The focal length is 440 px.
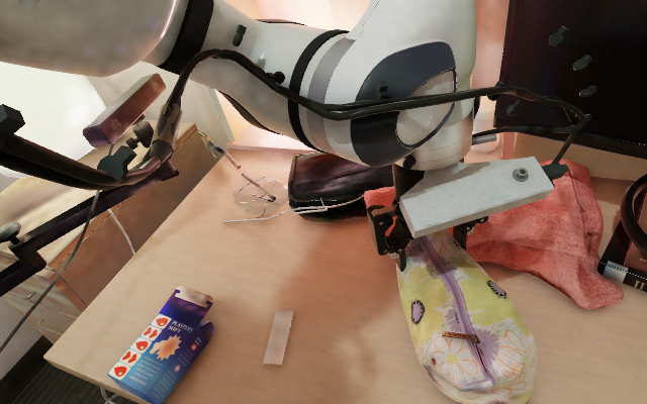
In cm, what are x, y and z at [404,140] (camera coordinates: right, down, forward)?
(5.9, -4.4, 31.7)

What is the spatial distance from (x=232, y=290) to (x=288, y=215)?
179 mm

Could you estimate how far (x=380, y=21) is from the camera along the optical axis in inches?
12.29

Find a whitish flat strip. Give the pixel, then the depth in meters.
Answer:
(280, 321), 0.638 meters

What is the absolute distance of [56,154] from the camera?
13.2 cm

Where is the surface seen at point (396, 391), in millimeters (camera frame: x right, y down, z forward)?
(89, 230, 531)

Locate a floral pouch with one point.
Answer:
[459, 356]

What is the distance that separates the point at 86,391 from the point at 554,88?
64.58 inches

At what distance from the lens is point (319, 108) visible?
0.291 meters

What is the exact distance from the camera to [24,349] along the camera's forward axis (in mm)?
1528

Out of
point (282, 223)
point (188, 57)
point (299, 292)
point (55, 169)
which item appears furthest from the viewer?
point (282, 223)

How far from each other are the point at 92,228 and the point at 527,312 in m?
0.912

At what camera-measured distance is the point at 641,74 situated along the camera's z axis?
0.483 m

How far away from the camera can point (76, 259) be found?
38.65 inches

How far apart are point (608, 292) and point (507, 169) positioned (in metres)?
0.295

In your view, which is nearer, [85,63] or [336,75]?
[85,63]

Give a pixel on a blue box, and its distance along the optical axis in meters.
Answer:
[156,357], 0.596 meters

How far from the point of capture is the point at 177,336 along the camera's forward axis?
24.17 inches

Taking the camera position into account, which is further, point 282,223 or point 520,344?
point 282,223

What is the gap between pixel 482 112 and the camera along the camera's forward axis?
74.7 cm
